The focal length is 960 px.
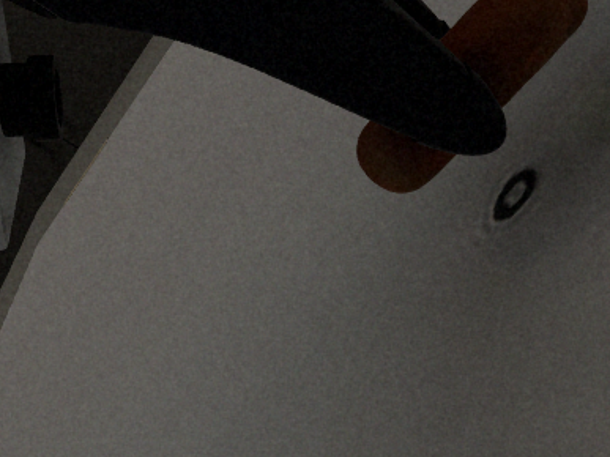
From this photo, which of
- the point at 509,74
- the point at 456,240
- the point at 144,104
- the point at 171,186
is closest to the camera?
the point at 509,74

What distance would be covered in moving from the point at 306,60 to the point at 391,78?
0.047 feet

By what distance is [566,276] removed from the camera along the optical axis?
0.151 metres

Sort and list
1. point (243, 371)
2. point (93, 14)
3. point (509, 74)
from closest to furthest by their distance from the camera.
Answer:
point (93, 14) < point (509, 74) < point (243, 371)

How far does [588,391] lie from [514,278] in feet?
0.116

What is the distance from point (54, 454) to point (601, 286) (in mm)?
300

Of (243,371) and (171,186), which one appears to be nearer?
(243,371)

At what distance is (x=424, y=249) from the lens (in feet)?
0.652

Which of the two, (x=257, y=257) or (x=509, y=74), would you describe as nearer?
(x=509, y=74)

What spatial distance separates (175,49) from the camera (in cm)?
90.3

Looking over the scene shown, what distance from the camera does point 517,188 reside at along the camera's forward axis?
7.09 inches

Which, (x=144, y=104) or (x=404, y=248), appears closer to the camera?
(x=404, y=248)

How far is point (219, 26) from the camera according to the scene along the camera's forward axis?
12.5 centimetres

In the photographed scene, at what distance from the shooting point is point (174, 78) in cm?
78.1

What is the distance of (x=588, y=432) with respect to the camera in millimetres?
126

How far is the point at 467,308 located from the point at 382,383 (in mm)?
23

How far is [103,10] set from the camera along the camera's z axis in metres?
0.119

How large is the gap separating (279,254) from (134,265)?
0.205 metres

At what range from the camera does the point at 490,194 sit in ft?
0.616

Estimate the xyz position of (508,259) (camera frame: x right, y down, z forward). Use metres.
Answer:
(0.035, 0.005, 0.168)

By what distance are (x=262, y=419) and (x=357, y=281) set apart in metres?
0.039

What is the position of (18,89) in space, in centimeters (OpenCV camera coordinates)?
(-4.4, -2.2, 14.7)

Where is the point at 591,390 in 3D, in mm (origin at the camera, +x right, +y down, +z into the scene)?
(38, 22, 130)
